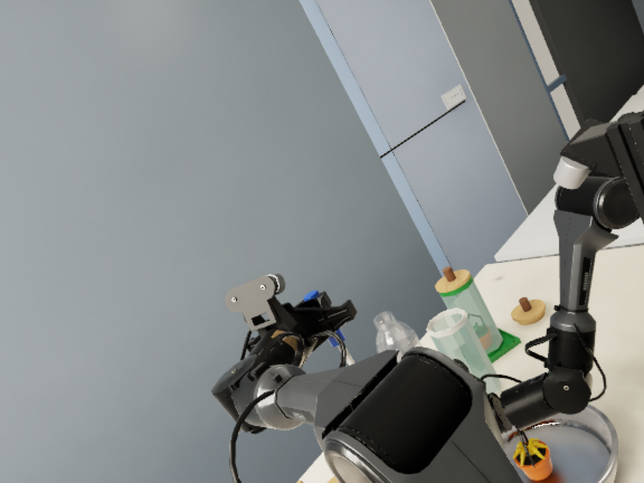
What's the 3D distance the wooden lid seen at (x=446, y=283) to the surface at (x=400, y=105)? Answer: Approximately 94 centimeters
distance camera the surface at (x=285, y=255) Answer: Approximately 163 centimeters
From where this photo was taken, how far away is the surface at (x=498, y=75)? Answer: Approximately 218 centimeters
The wooden lid seen at (x=446, y=283): how much farther than the yellow plant seen at (x=540, y=466)? Answer: Approximately 37 centimeters
distance from camera to the surface at (x=467, y=96)? Answer: Approximately 208 centimeters
Tell me the distance from the camera to the surface at (x=356, y=81). Answer: Approximately 181 centimeters
what depth is the surface at (x=8, y=167) at Answer: Approximately 129 centimeters
